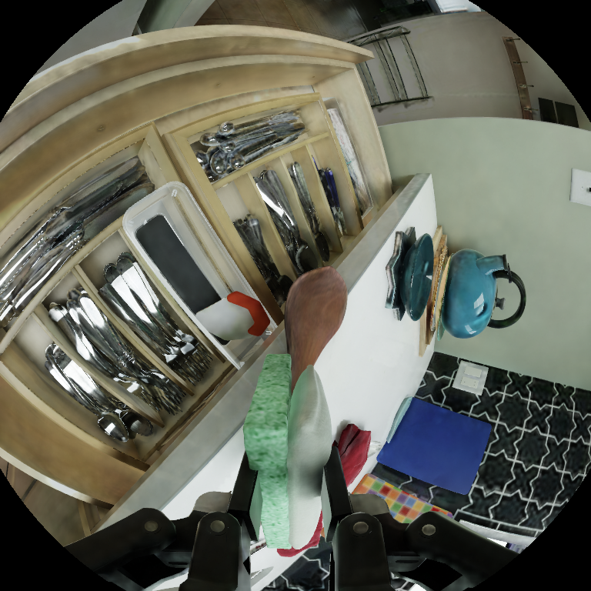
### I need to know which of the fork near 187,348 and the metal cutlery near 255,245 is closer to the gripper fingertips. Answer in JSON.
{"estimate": "fork"}

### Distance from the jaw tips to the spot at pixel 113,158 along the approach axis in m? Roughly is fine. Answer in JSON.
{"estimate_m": 0.09}

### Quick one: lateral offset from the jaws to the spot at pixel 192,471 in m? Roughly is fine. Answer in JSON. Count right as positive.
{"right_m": -0.07}

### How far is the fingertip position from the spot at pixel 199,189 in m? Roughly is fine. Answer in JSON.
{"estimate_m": 0.26}

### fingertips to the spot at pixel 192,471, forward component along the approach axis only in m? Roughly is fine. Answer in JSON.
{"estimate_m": 0.04}

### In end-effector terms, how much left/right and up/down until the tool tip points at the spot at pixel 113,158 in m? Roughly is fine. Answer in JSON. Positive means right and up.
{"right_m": -0.18, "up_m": 0.20}

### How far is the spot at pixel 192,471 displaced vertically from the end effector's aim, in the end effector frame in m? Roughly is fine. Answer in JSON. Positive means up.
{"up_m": -0.06}

